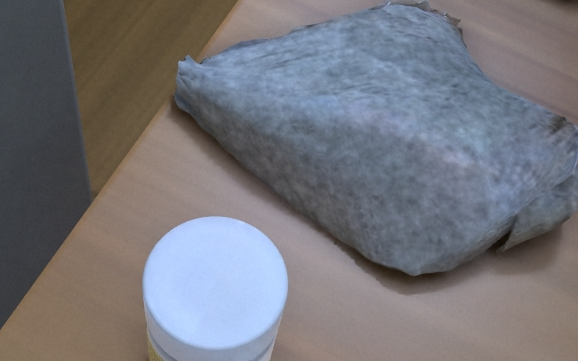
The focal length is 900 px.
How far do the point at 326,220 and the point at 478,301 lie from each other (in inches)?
2.38

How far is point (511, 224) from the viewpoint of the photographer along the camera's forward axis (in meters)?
0.315

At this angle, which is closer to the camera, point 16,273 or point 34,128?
point 34,128

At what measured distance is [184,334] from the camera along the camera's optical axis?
0.743ft

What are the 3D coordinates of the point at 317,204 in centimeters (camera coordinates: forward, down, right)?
(31.9, 0.8, 1.0)

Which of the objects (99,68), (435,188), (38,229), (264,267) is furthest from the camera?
(99,68)

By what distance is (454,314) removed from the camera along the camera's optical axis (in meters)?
0.313

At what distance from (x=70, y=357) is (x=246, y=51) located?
0.436ft

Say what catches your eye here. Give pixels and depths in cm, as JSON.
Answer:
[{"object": "grey cloth", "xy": [389, 77], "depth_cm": 32.6}]

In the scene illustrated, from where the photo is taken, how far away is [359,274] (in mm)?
316

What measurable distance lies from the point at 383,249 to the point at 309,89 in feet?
0.206

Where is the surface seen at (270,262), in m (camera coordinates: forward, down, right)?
(0.239, 0.022, -0.005)

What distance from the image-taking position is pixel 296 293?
1.018 ft

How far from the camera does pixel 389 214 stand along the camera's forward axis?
310mm

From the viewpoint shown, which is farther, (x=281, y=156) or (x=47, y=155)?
(x=47, y=155)

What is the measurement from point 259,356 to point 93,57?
1.068 meters

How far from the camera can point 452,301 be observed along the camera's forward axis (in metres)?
0.315

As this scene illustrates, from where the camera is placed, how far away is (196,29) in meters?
1.301
